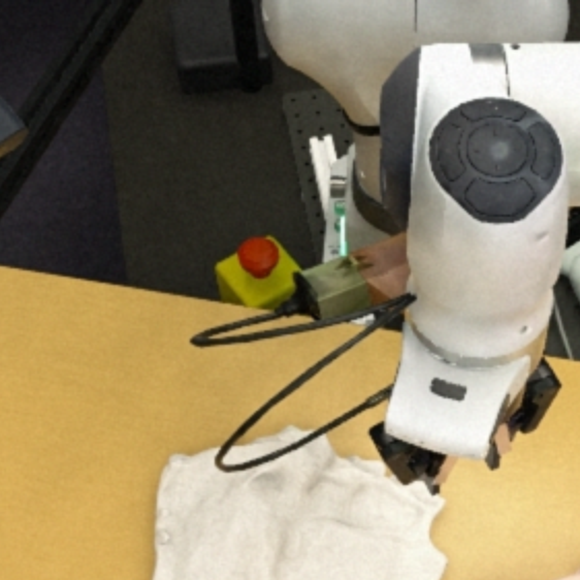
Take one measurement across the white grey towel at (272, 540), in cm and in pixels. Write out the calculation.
Real size ≈ 24.8 cm
Endpoints: (155, 559), (437, 515)
Apparent size = √((437 - 155)² + (559 - 515)²) = 285 px
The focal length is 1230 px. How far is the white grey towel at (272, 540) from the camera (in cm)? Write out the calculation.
Depth = focal length · real size / apparent size = 1230 · 24.8 / 285 = 107.0 cm
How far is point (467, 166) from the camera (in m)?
0.624
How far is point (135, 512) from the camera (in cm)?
110.2
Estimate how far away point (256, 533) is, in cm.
104.9
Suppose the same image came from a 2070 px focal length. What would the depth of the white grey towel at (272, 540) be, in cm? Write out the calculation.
Depth = focal length · real size / apparent size = 2070 · 24.8 / 285 = 180.1 cm
